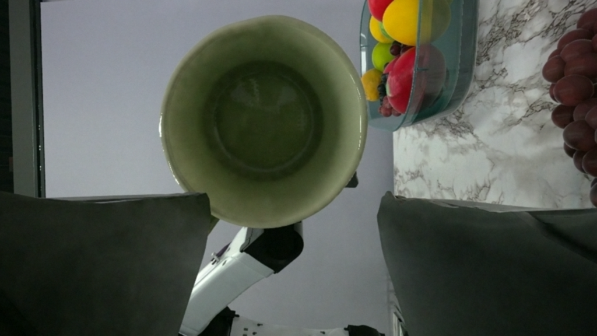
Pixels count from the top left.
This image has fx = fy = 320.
So how far away from us is the spot at pixel x=311, y=185 in this picture? In centimeters, please. Roughly is fine. Just the number. 16
How far into the scene is the green mug near x=284, y=95, counting from the camera? In centimeters, please. Roughly is fine. Just the number. 20
Please determine how far apart the spot at pixel x=179, y=9 and the green mug near x=284, y=95 are. In centimeters, please. Roughly is fine. Just the number. 81
how far is it the spot at pixel x=365, y=296 to the spot at pixel x=123, y=247
In centimeters, please. Roughly is fine. Just the number. 87
How far off is the spot at pixel x=179, y=9 from whoever took this picture? In centimeters, please. Roughly is fine. Just the number. 85
